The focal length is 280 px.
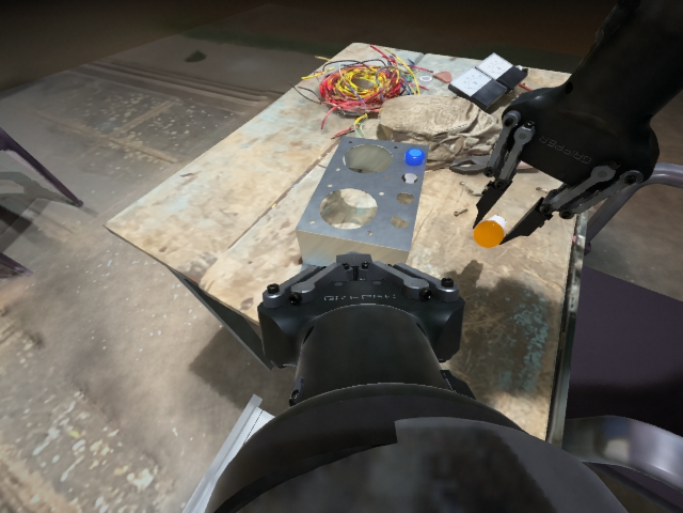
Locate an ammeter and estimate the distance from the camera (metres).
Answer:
(493,68), 0.582 metres

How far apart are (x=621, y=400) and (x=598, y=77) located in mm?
642

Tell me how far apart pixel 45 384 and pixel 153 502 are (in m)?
0.62

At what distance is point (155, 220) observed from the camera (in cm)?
43.7

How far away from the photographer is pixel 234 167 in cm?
51.1

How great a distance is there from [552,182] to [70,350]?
1597 mm

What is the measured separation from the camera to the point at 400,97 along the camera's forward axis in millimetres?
556

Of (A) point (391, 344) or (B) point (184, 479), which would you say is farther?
(B) point (184, 479)

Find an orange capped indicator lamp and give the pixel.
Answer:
(493, 231)

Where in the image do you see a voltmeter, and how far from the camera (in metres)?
[472,82], 0.556 metres

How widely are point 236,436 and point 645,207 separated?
1998 mm

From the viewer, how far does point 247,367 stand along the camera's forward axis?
3.299ft

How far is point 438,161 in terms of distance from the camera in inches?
19.03

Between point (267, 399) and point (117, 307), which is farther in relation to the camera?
point (117, 307)

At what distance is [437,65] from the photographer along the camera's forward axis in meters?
0.74

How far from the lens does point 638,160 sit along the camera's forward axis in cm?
16.2

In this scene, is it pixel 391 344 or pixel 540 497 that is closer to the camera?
pixel 540 497

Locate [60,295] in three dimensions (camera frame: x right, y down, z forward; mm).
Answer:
(-1245, 172, 1230)

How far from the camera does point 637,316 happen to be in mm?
606

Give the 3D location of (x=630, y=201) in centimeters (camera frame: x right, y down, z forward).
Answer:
(145.0, -27.6, 139.6)
